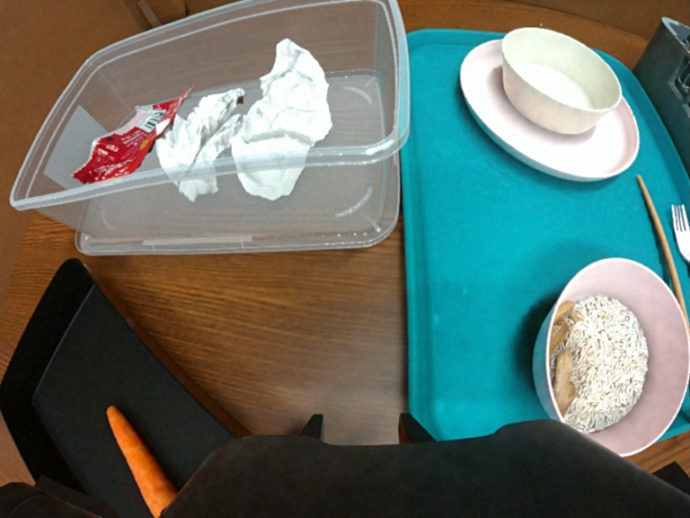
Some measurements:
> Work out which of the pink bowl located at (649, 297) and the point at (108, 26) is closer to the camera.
The pink bowl located at (649, 297)
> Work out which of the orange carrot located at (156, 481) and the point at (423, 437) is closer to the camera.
The point at (423, 437)
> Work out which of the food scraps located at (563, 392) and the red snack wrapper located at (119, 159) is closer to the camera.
The food scraps
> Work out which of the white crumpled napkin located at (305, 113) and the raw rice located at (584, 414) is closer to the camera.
The raw rice
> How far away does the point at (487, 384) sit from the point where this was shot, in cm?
About 19.6cm
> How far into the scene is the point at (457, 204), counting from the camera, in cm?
About 24.6cm
